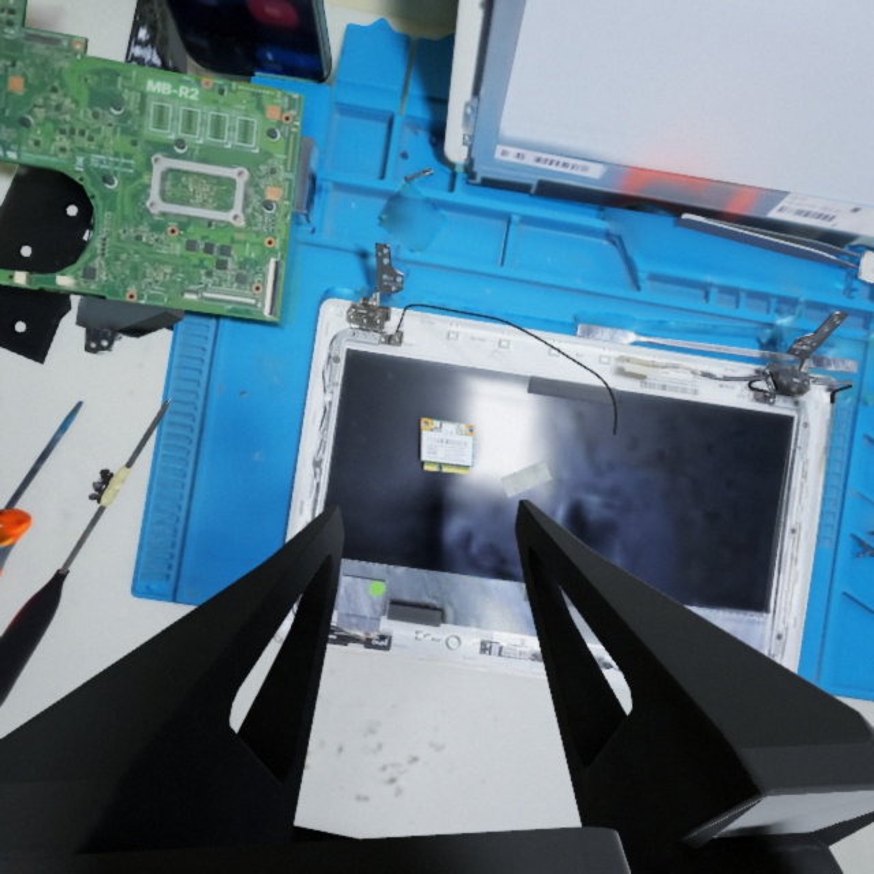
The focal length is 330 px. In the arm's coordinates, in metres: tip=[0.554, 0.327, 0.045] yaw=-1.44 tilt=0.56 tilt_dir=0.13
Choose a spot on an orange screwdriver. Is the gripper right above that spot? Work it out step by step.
Orange screwdriver: pixel (19, 526)
Where the gripper would land: (429, 482)
Gap right in the picture ≈ -0.223 m
Gap up in the picture ≈ -0.016 m
Picture right, in the arm's axes = (cos(yaw), sin(yaw)) = (cos(-1.44), sin(-1.44)) = (0.130, -0.991)
Picture up, in the arm's axes = (-sin(yaw), cos(yaw)) = (0.991, 0.130)
Move = gap right * picture right + gap up * picture up = -0.223 * (0.130, -0.991) + (-0.016) * (0.991, 0.130) = (-0.045, 0.219) m
Goal = tip + move = (0.554, 0.327) + (-0.045, 0.219) = (0.509, 0.546) m
Length of the move = sqrt((-0.045)^2 + 0.219^2) = 0.224 m
Lined up (within 0.02 m)? 0.224 >= 0.02, so no
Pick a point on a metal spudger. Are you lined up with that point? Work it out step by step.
Metal spudger: pixel (624, 335)
Where the gripper would land: (429, 482)
Gap right in the picture ≈ 0.117 m
Gap up in the picture ≈ 0.083 m
Picture right, in the arm's axes = (cos(yaw), sin(yaw)) = (cos(-1.44), sin(-1.44)) = (0.130, -0.991)
Picture up, in the arm's axes = (-sin(yaw), cos(yaw)) = (0.991, 0.130)
Move = gap right * picture right + gap up * picture up = 0.117 * (0.130, -0.991) + 0.083 * (0.991, 0.130) = (0.097, -0.105) m
Goal = tip + move = (0.554, 0.327) + (0.097, -0.105) = (0.651, 0.222) m
Length of the move = sqrt(0.097^2 + (-0.105)^2) = 0.143 m
Lined up (within 0.02 m)? 0.143 >= 0.02, so no
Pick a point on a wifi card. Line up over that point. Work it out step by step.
Wifi card: pixel (443, 451)
Where the gripper would land: (429, 482)
Gap right in the picture ≈ 0.009 m
Gap up in the picture ≈ 0.019 m
Picture right, in the arm's axes = (cos(yaw), sin(yaw)) = (cos(-1.44), sin(-1.44)) = (0.130, -0.991)
Picture up, in the arm's axes = (-sin(yaw), cos(yaw)) = (0.991, 0.130)
Move = gap right * picture right + gap up * picture up = 0.009 * (0.130, -0.991) + 0.019 * (0.991, 0.130) = (0.020, -0.006) m
Goal = tip + move = (0.554, 0.327) + (0.020, -0.006) = (0.574, 0.321) m
Length of the move = sqrt(0.020^2 + (-0.006)^2) = 0.021 m
Already lined up (within 0.02 m)? 0.021 >= 0.02, so no
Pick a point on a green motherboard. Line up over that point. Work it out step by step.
Green motherboard: pixel (193, 231)
Where the gripper would land: (429, 482)
Gap right in the picture ≈ -0.117 m
Gap up in the picture ≈ 0.136 m
Picture right, in the arm's axes = (cos(yaw), sin(yaw)) = (cos(-1.44), sin(-1.44)) = (0.130, -0.991)
Picture up, in the arm's axes = (-sin(yaw), cos(yaw)) = (0.991, 0.130)
Move = gap right * picture right + gap up * picture up = -0.117 * (0.130, -0.991) + 0.136 * (0.991, 0.130) = (0.120, 0.134) m
Goal = tip + move = (0.554, 0.327) + (0.120, 0.134) = (0.674, 0.461) m
Length of the move = sqrt(0.120^2 + 0.134^2) = 0.180 m
Already lined up (within 0.02 m)? 0.180 >= 0.02, so no
